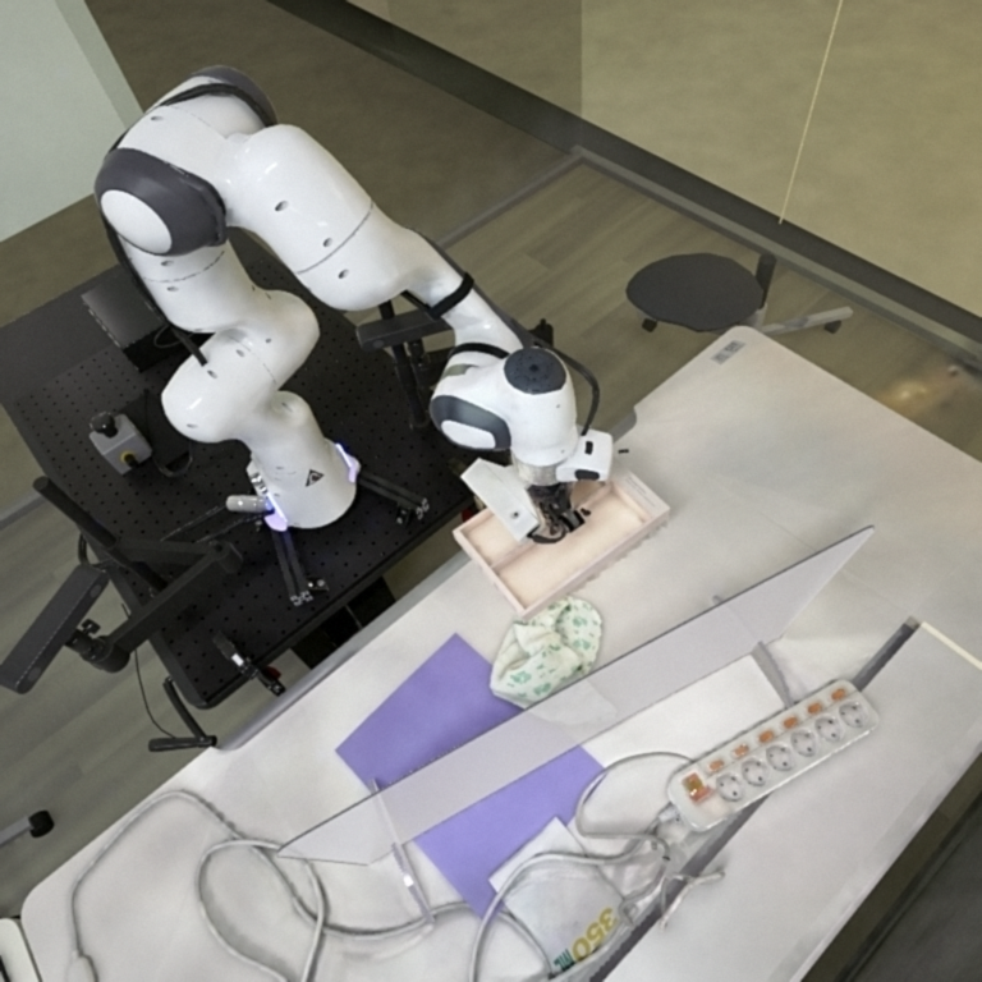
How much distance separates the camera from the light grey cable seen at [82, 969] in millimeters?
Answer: 948
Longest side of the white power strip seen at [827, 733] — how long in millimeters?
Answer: 338
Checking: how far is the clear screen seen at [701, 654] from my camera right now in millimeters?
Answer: 918
